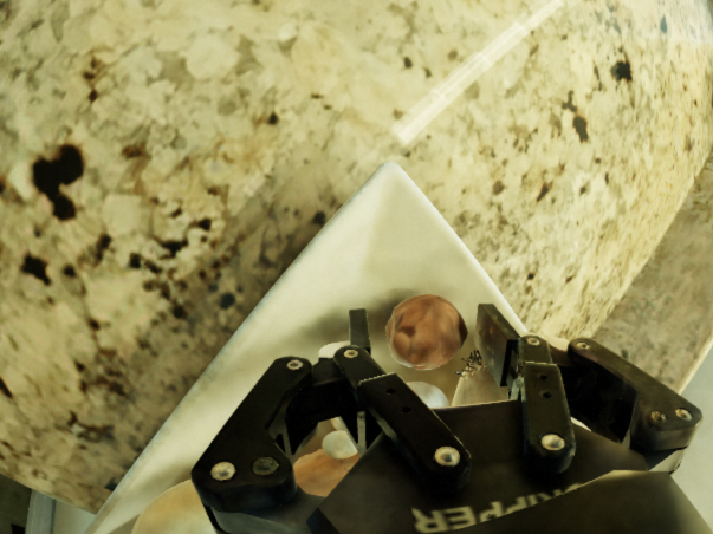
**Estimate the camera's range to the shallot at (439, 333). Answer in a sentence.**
It's 15.3 cm away.

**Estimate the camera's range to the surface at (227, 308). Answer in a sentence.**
It's 15.6 cm away.

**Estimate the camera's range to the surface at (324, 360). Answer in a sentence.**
It's 13.0 cm away.

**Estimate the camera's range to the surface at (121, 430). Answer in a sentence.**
It's 15.5 cm away.

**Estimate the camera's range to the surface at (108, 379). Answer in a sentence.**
It's 14.3 cm away.

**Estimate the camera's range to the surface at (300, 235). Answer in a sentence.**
It's 15.7 cm away.

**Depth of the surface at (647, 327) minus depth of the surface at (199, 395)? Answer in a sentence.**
It's 14.4 cm deeper.

